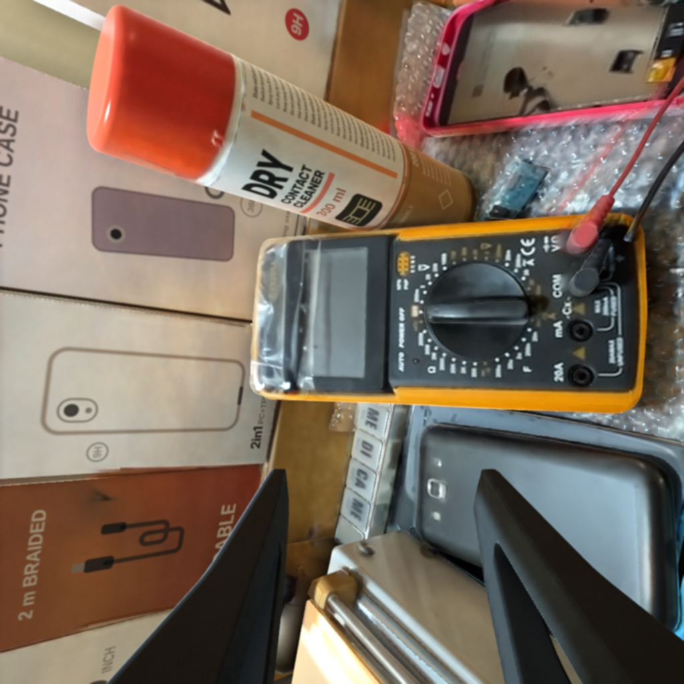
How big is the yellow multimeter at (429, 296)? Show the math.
Actual span: about 18.0 cm
Edges: (255, 290), (647, 305)
Span in the image = sqrt((647 - 255)^2 + (305 - 290)^2) = 392 px
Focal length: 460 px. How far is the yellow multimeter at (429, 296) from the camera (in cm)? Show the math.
Distance from the camera = focal length * actual span / span in the image = 460 * 18.0 / 392 = 21.1 cm
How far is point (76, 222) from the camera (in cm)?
23.1
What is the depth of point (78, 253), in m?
0.234
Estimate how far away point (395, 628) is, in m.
0.214
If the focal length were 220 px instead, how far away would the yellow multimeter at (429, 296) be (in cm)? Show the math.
Distance from the camera = focal length * actual span / span in the image = 220 * 18.0 / 392 = 10.1 cm
